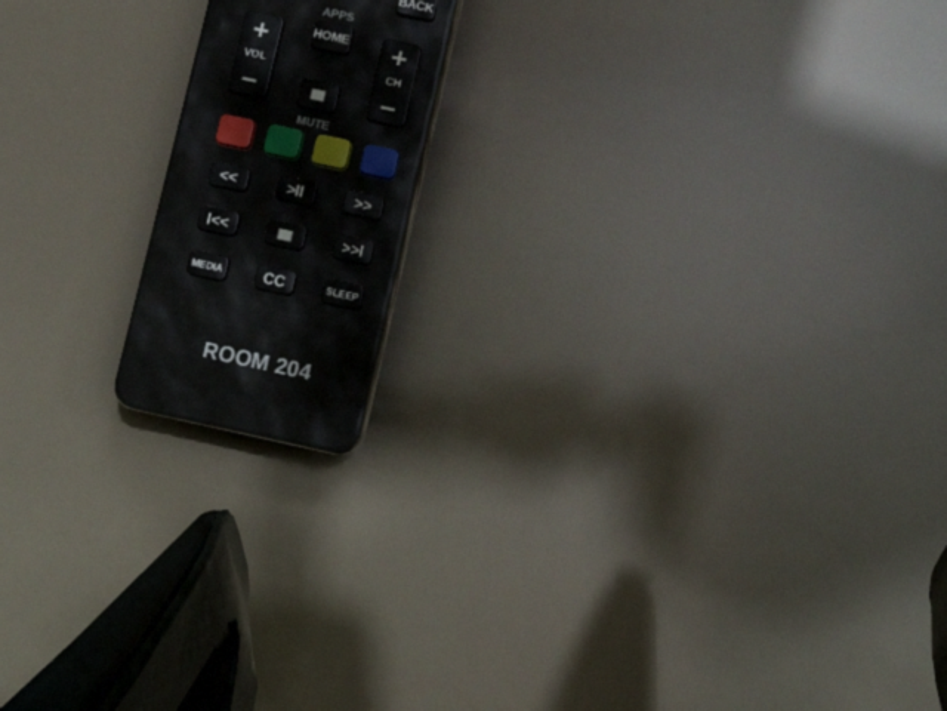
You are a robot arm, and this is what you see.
Operator: Along the gripper's forward direction, how far do the fingertips have left to the black remote control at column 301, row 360? Answer in a sentence.
Robot: Depth-wise, along the approach, the black remote control lies in front of the fingers by 6 centimetres.
Operator: Distance between end-effector fingertips and the surface at column 903, row 277? Answer in a sentence.
Robot: The distance from the fingertips to the surface at column 903, row 277 is 12 centimetres.
Operator: My fingers vs the black remote control: how far apart, left to right? Answer in a sentence.
Robot: To be in line with the black remote control, the fingertips should slide 5 centimetres to the left.
Operator: Would the hand remain short of the surface at column 191, row 374 following a 10 centimetres forward move along its axis?
Robot: No.
